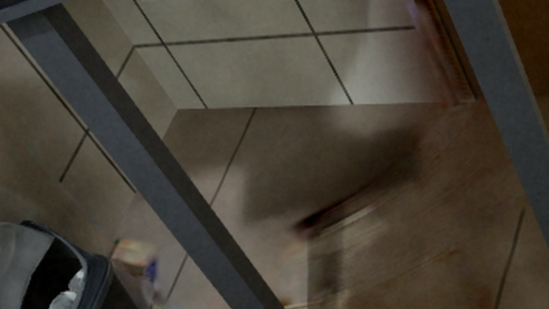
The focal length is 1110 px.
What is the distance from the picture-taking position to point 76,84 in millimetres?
1167

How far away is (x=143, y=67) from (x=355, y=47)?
447mm

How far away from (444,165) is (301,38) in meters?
0.322

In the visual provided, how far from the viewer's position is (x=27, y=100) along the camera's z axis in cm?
182.4

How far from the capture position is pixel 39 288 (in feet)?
5.989

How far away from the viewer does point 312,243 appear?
1.817 m

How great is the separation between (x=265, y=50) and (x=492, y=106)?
818 mm

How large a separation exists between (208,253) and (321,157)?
593mm

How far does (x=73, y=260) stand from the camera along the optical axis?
1.789 meters

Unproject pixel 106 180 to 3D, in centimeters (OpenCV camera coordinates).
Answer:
(-30.5, 4.8, 200.2)

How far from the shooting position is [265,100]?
2064 millimetres

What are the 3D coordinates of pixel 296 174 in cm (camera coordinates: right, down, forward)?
(3.9, 3.5, 193.2)

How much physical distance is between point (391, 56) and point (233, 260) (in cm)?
59.1

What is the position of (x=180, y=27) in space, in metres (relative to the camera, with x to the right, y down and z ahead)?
(-0.167, -0.227, 1.972)

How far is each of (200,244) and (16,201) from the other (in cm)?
55.6

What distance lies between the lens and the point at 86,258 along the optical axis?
171.4 centimetres

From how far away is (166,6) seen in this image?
1.939m

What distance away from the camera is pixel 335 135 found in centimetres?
195.5
